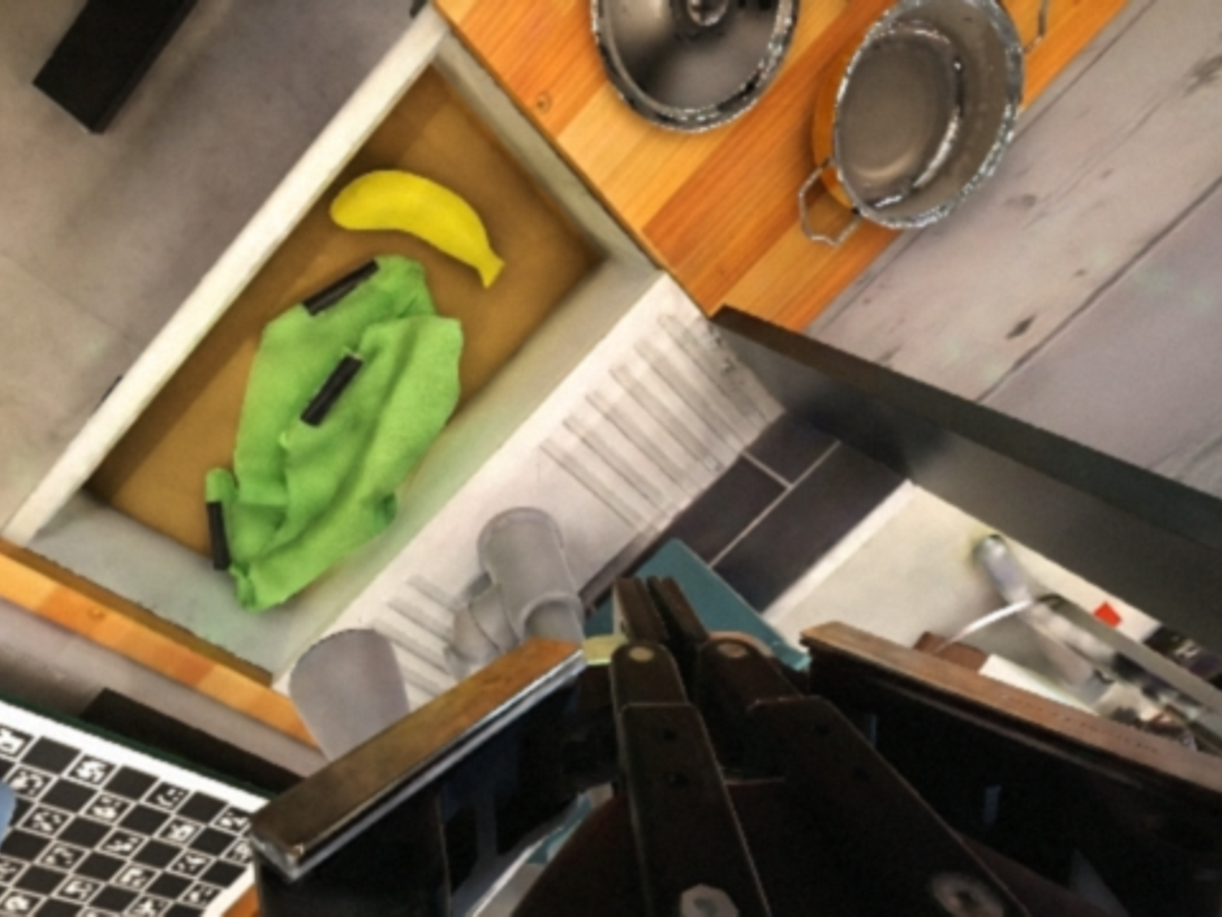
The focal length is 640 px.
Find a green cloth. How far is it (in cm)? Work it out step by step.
Position in the image: (380, 401)
Endpoints: (234, 598), (417, 262)
Span in pixels = √((417 - 234)² + (598 - 262)²) = 383 px
Physical span ≈ 24.4 cm
Distance = focal length · physical span / span in pixels = 640 · 24.4 / 383 = 40.8 cm
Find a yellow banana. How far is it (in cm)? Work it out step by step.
Position in the image: (411, 207)
Endpoints: (346, 186), (488, 247)
Span in pixels = √((488 - 346)² + (247 - 186)²) = 155 px
Physical span ≈ 8.3 cm
Distance = focal length · physical span / span in pixels = 640 · 8.3 / 155 = 34.3 cm
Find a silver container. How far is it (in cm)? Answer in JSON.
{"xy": [961, 85], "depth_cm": 32.0}
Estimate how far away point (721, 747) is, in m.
0.118
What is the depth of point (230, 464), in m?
0.406
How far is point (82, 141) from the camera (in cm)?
71.9
